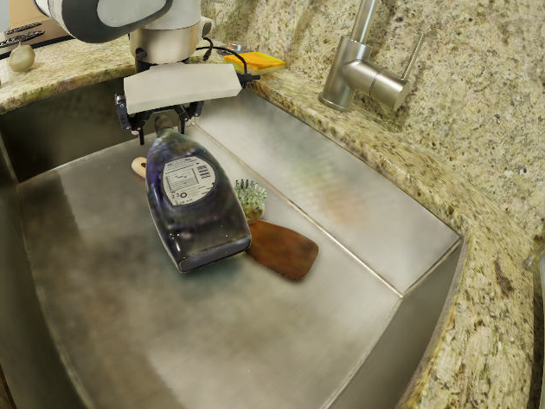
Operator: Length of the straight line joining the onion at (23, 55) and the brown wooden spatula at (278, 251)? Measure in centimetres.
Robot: approx 55.8 cm
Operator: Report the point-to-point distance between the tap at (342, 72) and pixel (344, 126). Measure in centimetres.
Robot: It's about 8.1 cm.
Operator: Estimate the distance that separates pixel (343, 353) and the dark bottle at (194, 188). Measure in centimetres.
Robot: About 26.8 cm apart.
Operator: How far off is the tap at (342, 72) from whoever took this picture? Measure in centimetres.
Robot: Roughly 33.5 cm from the viewpoint.
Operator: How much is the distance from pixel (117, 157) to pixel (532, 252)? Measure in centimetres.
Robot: Approximately 68.1 cm.
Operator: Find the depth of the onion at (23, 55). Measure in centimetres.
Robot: Roughly 27.4 cm from the viewpoint.
